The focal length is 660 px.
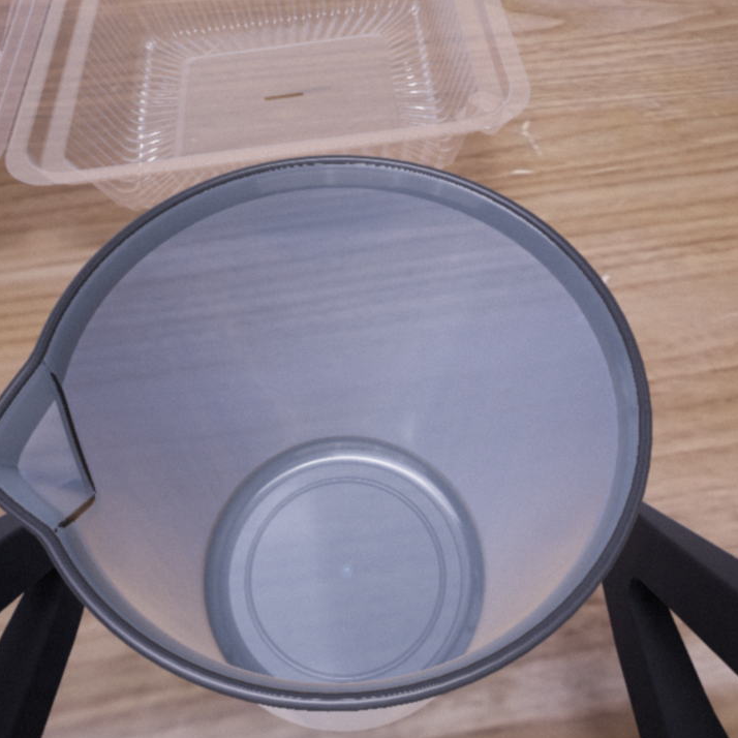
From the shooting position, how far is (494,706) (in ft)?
0.475

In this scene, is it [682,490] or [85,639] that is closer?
[85,639]

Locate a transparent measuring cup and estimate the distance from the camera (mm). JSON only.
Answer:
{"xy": [370, 400], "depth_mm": 153}

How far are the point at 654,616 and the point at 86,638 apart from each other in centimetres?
12.1

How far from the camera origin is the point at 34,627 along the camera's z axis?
0.100 metres

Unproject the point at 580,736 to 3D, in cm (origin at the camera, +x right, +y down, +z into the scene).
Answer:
(4.6, 7.9, 14.2)

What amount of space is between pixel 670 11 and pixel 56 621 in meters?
0.331

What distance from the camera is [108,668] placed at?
0.147m

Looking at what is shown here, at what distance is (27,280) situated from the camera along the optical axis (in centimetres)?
20.3

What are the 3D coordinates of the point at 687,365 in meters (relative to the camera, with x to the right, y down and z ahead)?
(0.094, -0.001, 0.193)

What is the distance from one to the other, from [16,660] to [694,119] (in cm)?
27.5

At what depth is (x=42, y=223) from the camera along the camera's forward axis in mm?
215

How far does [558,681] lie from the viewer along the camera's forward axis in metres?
0.148

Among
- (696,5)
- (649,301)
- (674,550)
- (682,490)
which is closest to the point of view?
(674,550)

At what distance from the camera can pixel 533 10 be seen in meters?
0.289

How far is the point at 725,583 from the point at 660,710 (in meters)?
0.028

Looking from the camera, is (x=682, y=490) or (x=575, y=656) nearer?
(x=575, y=656)

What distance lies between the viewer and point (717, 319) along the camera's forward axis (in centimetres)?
20.2
